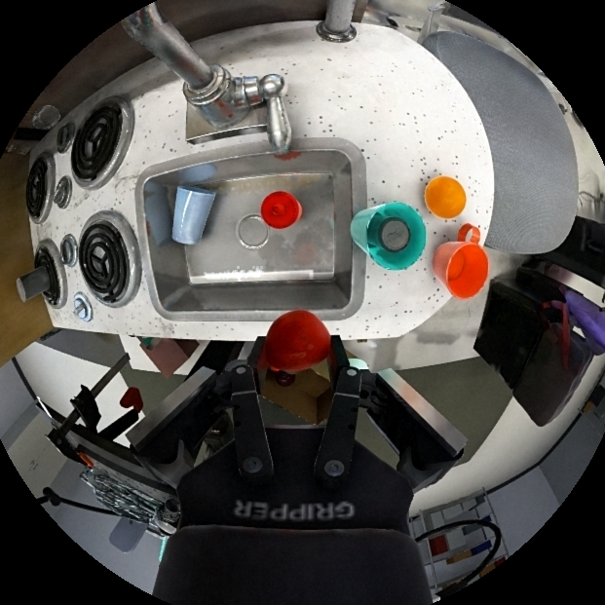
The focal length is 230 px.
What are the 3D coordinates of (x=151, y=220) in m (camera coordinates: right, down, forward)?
(-0.176, -0.095, 0.214)

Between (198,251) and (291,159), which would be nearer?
(291,159)

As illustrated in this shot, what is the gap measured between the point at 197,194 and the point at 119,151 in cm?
12.2

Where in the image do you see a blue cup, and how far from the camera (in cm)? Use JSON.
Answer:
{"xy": [188, 220], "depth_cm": 23.0}

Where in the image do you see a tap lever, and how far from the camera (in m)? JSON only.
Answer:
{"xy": [275, 110], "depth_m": 0.133}

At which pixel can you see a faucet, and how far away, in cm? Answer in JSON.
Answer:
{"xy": [183, 67], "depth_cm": 6.8}

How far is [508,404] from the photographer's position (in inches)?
43.35

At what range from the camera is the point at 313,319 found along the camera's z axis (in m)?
0.139

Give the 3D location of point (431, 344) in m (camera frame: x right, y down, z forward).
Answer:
(0.573, 0.188, 0.899)

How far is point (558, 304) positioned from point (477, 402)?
993 mm

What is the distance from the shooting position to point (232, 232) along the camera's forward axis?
27.5 centimetres

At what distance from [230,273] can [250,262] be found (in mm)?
33

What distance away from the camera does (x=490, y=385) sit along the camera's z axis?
3.307ft

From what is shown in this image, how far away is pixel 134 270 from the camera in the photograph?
0.716ft

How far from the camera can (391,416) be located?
94 millimetres

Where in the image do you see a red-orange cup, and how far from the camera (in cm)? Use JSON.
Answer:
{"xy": [462, 268], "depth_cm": 21.2}

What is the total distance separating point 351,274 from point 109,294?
1.003ft

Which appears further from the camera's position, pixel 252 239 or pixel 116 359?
pixel 116 359

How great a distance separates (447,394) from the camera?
1.019 metres

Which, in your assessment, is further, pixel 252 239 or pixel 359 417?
pixel 359 417

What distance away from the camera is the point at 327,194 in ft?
0.833

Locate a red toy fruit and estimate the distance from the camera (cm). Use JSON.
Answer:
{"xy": [285, 338], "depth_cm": 13.1}
